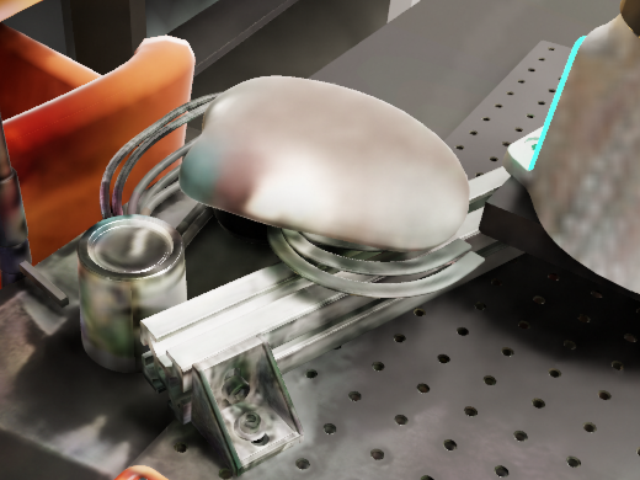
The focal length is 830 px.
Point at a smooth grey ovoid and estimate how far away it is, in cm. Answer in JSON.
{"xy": [267, 177], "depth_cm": 41.6}
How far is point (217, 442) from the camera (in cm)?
37.8
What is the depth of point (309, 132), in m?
0.436
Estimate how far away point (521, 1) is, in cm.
83.5
